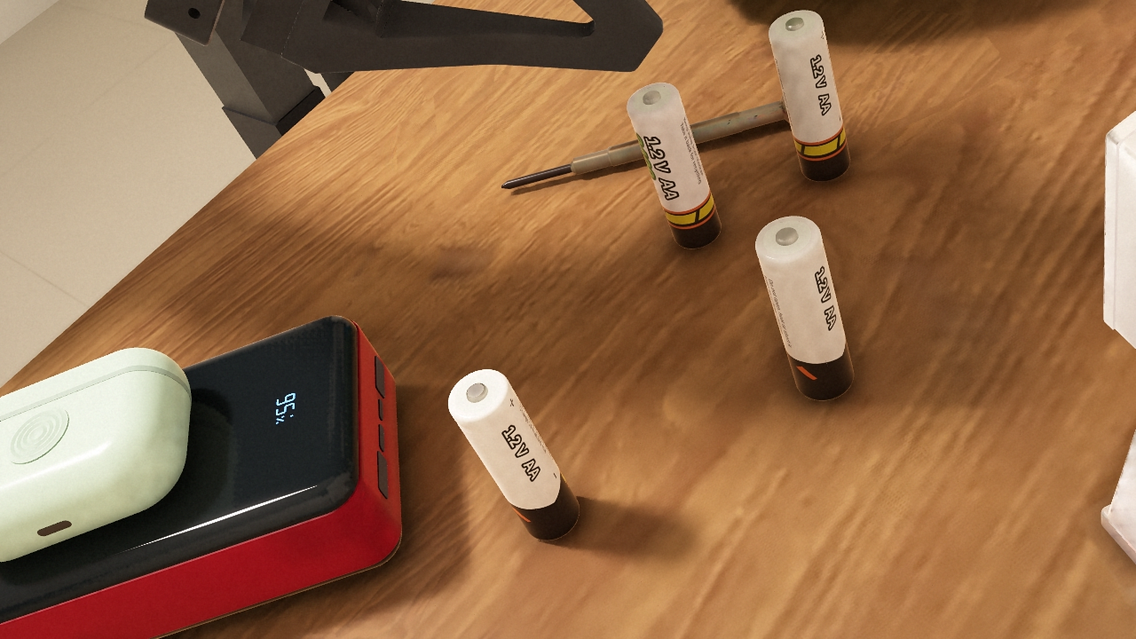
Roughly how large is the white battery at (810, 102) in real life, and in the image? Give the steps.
Real span ~ 5.0 cm
Opposite edges: (792, 11), (826, 181)
Span in the image = sqrt((826 - 792)**2 + (181 - 11)**2) = 173 px
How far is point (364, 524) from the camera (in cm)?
26.8
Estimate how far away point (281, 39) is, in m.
0.244
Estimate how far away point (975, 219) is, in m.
0.296
